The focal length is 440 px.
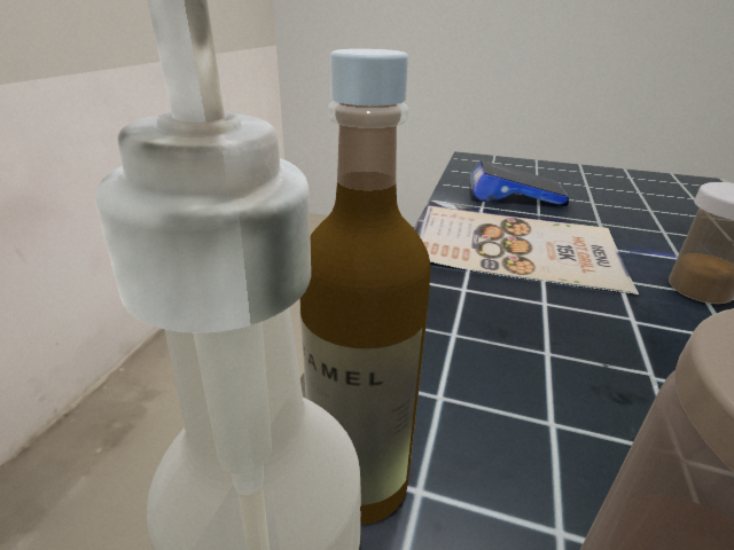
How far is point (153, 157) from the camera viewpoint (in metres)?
0.081

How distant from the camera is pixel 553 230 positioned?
28.89 inches

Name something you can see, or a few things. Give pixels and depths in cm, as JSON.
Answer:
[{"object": "light blue cylinder", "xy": [350, 80], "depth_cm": 18.1}, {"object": "paper menu sheet", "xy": [453, 232], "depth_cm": 72.1}, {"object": "blue handheld card terminal", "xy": [489, 179], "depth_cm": 81.8}]

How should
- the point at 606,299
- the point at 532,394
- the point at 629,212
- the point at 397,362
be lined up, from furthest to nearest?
1. the point at 629,212
2. the point at 606,299
3. the point at 532,394
4. the point at 397,362

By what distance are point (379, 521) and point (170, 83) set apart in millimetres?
315

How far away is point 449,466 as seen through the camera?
0.352 meters

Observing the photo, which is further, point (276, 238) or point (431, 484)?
point (431, 484)

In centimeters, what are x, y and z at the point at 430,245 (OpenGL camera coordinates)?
(9.6, 4.4, -67.2)

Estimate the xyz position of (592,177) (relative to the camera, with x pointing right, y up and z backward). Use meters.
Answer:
(0.501, 0.218, -0.988)

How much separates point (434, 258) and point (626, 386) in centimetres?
28.8

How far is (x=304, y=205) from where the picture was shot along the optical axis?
0.098 meters

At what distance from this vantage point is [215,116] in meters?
0.089

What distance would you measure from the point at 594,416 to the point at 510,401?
73 millimetres

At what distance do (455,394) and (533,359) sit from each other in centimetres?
10.4

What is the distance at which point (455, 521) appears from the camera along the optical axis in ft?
1.032

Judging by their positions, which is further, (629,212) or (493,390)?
(629,212)

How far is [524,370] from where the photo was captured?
1.473 feet

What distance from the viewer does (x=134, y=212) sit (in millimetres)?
82
